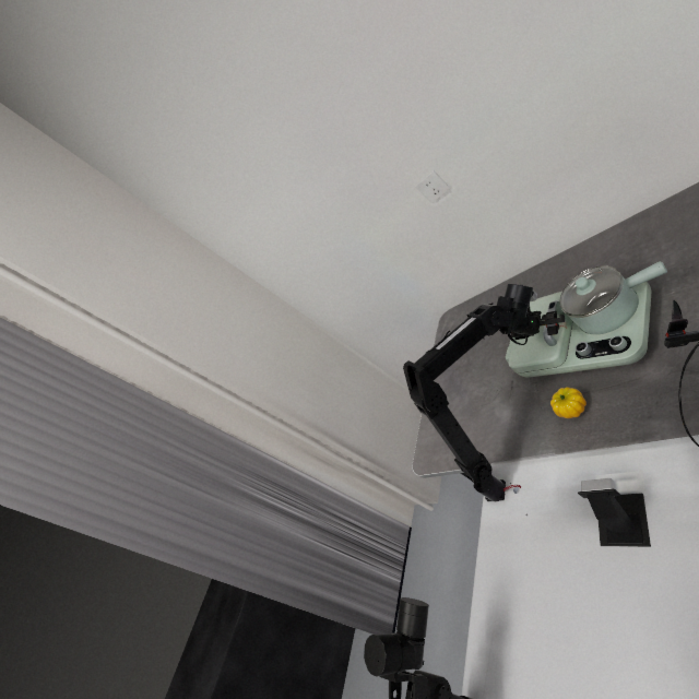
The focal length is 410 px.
From where the picture was taken, the small green pot located at (622,315) is about 104.1 cm away.
Depth comparison of the spot at (222,644) and the spot at (655,122): the farther is the spot at (222,644).
Of the spot at (168,205) and the clear lid located at (606,280), the camera is farther from the spot at (168,205).
Between the spot at (466,329) and the spot at (275,208), the lens is nearest to the spot at (466,329).
